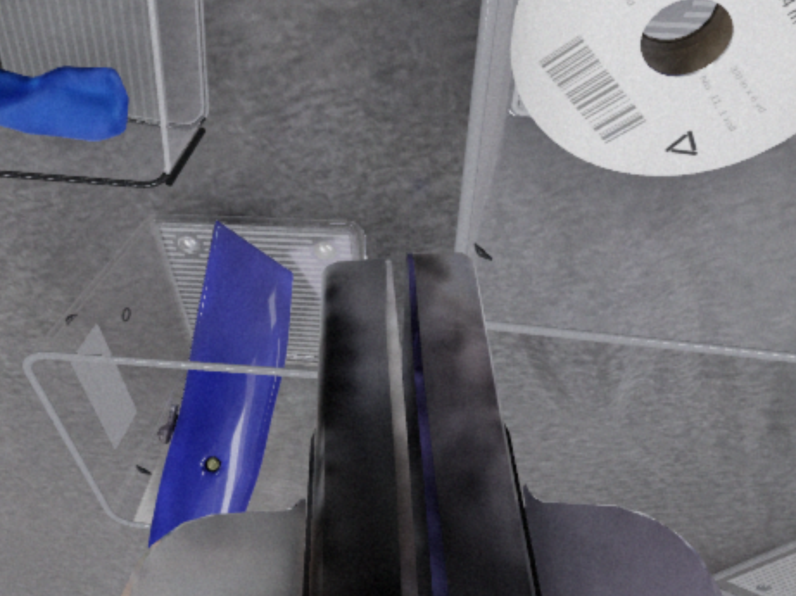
> Would a move to the left bring the gripper in line with the surface at (73, 479)? Write 1 for yes and 0 for no.
1
> Along the gripper's pointing direction, how far is the fingertip plane from the surface at (558, 422)? (in inches)
Approximately 6.4 inches
> How far sideways must you move the gripper to be aligned with the surface at (558, 422)? (in inches)
Right: 3.4 inches
> how far ahead along the gripper direction is the surface at (73, 479)
(in inches)
Approximately 8.5 inches
